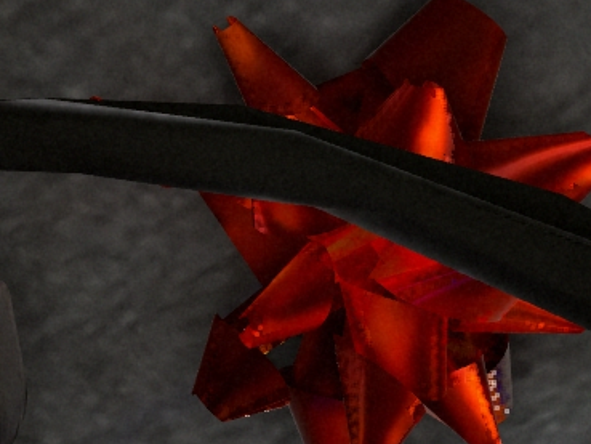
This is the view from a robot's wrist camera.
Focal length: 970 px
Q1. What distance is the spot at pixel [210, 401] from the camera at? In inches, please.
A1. 5.1 in

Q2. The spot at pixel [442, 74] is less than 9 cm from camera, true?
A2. no

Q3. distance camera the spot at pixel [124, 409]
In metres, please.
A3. 0.162 m

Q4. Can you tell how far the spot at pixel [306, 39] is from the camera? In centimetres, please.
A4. 13.4 cm

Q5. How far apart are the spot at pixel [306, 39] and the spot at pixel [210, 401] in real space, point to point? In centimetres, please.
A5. 5.1 cm

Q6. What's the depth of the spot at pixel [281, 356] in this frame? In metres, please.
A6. 0.156 m

